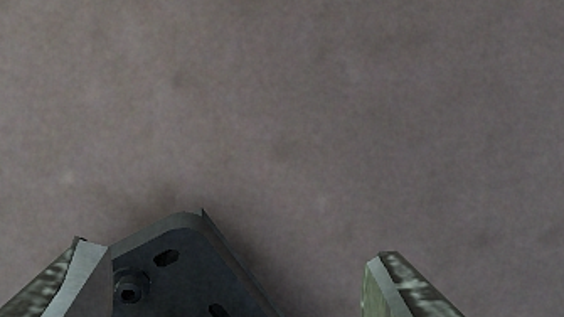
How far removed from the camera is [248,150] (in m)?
0.39

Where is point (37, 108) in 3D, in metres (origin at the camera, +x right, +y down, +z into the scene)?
(-0.089, -0.018, 0.379)

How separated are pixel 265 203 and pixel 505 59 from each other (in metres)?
0.10

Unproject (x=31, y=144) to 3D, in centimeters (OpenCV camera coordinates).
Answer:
(-9.3, -0.5, 38.7)

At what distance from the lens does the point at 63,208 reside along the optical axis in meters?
0.40

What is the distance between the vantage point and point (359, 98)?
0.38 metres

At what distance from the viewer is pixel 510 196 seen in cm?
40.7

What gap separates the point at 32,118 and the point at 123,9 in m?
0.06

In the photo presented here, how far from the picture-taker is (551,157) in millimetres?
398

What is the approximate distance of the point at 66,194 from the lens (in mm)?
400

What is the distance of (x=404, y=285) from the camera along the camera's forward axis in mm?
129

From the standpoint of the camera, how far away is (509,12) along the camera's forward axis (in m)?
0.37

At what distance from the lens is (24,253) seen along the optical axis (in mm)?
414

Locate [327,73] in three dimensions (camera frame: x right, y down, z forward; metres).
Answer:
(0.016, -0.031, 0.376)
